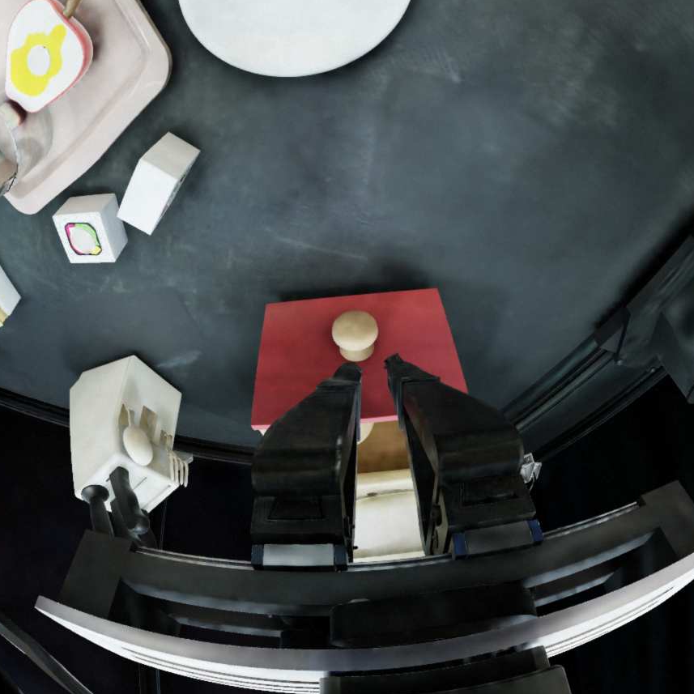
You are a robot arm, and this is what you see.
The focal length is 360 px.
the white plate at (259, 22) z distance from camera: 106 millimeters
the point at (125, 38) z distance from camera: 100 millimeters
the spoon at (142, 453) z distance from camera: 234 millimeters
